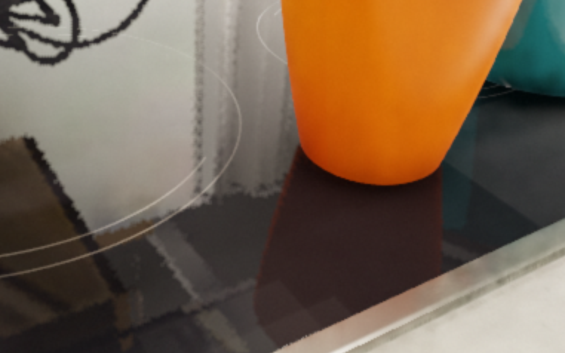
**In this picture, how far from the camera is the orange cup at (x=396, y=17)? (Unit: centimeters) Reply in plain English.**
Its depth is about 17.1 centimeters.

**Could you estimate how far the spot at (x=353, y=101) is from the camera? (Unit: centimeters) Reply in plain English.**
Estimated at 19.2 centimeters.

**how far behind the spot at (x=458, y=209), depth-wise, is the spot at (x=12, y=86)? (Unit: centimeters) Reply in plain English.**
by 4.9 centimeters

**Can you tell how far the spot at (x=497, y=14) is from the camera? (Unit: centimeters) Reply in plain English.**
It's roughly 17.8 centimeters from the lens.

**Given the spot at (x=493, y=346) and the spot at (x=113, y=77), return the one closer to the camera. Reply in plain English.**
I'd say the spot at (x=493, y=346).

